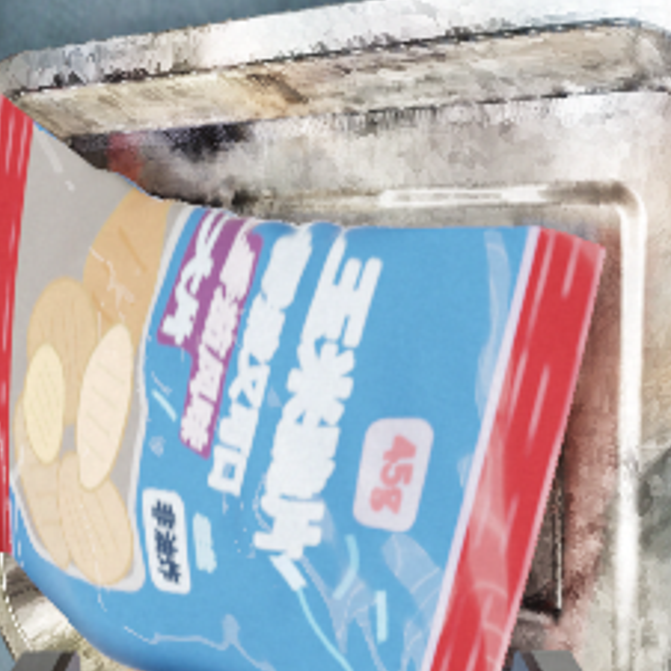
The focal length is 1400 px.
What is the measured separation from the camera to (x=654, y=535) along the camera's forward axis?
28.9 cm

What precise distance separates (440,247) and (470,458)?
4.5cm

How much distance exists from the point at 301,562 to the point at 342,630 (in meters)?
0.018

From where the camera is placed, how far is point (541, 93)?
0.298m

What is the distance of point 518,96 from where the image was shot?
30.2cm

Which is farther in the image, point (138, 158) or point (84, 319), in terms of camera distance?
point (138, 158)

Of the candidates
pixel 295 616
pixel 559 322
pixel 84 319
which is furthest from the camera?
pixel 84 319

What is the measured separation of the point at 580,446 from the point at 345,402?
5.1 centimetres

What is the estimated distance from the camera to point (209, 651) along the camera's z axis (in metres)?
0.332

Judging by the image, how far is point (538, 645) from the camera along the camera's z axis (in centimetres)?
30.9

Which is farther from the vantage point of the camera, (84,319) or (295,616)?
(84,319)

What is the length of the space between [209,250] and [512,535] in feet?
0.327

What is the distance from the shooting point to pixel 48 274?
0.375 m

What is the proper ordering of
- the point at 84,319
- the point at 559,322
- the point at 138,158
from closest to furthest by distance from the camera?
the point at 559,322
the point at 84,319
the point at 138,158

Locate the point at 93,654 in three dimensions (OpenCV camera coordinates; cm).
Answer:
(-7.2, 9.5, 40.9)

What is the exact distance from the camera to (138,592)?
1.109ft

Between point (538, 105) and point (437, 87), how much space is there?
0.079ft

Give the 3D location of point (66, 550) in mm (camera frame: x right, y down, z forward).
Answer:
(-70, 56, 360)

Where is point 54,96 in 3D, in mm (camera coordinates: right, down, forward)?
(-76, -64, 385)

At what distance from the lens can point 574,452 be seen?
0.299 meters

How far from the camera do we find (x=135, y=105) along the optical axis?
37.3 centimetres

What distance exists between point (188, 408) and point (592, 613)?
0.336ft
